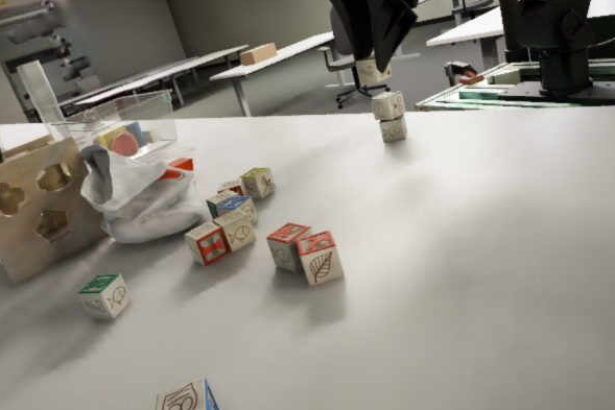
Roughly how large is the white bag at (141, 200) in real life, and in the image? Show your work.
Actual span ~ 14.0 cm
Endpoints: (81, 186), (201, 215)
Apparent span = sqrt((201 - 81)**2 + (215 - 186)**2) = 123 px
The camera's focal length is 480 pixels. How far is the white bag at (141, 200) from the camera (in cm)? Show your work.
Distance = focal length * actual span / apparent span = 480 * 14.0 / 123 = 54.6 cm
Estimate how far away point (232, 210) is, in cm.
51.9
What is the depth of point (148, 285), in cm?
48.2
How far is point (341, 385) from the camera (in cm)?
28.5
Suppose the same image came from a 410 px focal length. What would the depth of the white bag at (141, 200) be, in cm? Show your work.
Distance = focal length * actual span / apparent span = 410 * 14.0 / 123 = 46.7 cm
